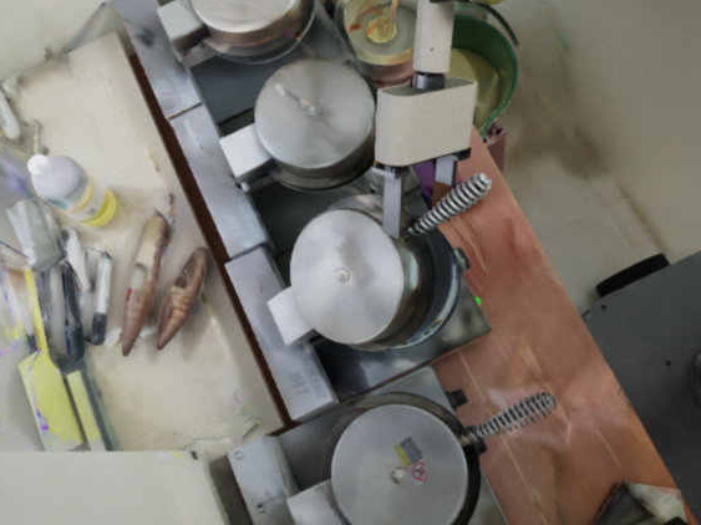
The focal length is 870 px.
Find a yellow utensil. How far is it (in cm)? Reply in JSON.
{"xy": [55, 421], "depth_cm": 131.3}
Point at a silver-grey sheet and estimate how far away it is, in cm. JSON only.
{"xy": [636, 520], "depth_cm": 127.2}
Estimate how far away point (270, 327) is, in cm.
127.0
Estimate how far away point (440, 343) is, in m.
1.33
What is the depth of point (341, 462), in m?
1.14
